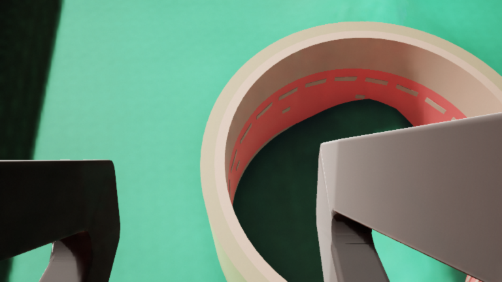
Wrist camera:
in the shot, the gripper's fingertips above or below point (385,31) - Below.
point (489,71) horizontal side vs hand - Right.
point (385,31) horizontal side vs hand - Right.
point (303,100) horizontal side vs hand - Right.
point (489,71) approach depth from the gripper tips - 2 in.
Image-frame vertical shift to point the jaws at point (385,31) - Up.
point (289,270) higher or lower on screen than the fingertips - Lower.
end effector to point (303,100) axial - 3 in.
